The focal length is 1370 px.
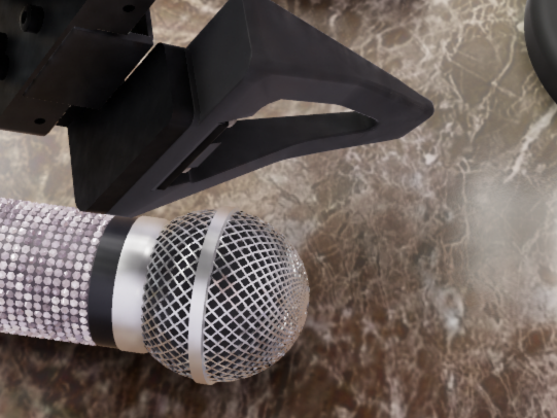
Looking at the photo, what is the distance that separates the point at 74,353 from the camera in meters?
0.422

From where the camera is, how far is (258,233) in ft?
1.283

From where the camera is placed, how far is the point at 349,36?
1.578 ft

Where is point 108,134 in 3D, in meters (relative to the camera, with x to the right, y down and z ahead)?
(-0.038, -0.017, 0.313)

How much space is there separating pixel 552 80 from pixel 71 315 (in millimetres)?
177

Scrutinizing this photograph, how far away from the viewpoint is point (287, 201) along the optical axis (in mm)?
446

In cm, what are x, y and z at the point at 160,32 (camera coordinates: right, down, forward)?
(-4.2, -6.2, 48.6)

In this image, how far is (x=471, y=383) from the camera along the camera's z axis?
40.9 centimetres

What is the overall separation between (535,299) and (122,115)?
6.64 inches

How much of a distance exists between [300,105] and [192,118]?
178mm

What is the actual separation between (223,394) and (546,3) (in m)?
0.172

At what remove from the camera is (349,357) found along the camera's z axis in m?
0.416

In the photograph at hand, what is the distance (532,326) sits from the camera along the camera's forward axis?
418mm

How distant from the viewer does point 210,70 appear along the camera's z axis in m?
0.291

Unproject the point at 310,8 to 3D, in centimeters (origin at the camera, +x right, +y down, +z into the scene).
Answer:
(1.1, -7.1, 48.8)

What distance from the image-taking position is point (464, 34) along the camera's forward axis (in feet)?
1.571
